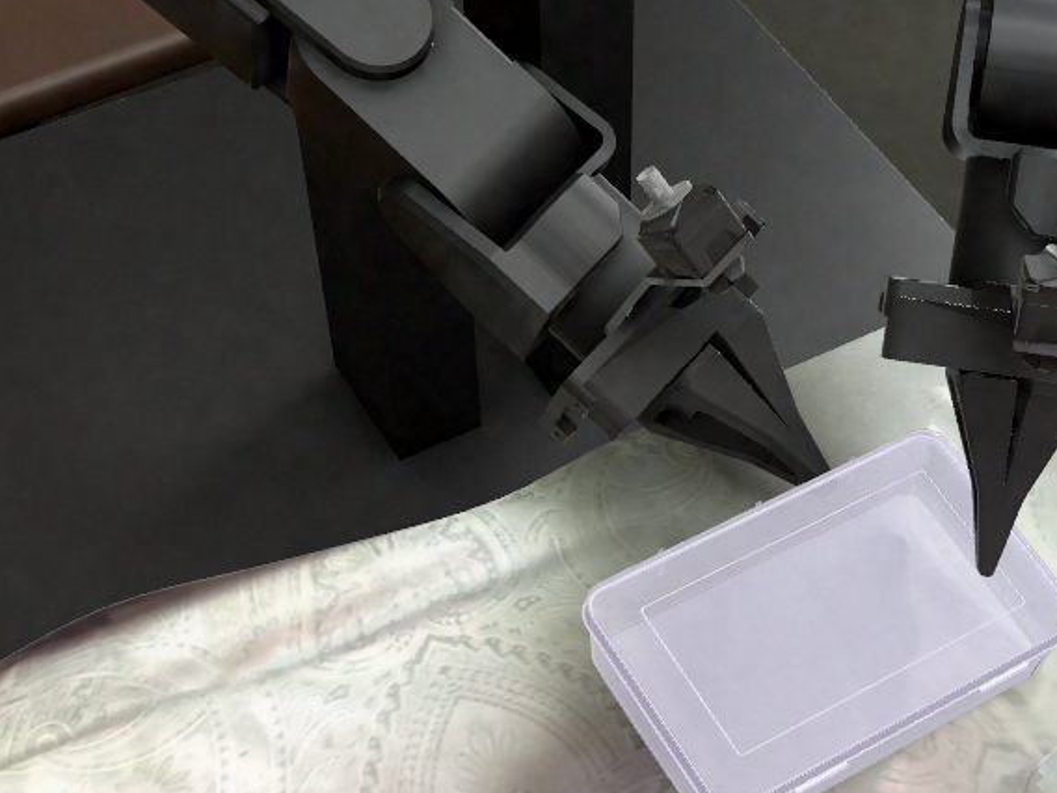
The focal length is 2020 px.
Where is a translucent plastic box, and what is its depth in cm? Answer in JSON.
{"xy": [721, 684], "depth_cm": 70.4}
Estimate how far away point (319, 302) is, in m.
1.163
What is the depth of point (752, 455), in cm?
78.2
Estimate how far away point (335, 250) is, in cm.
102.9
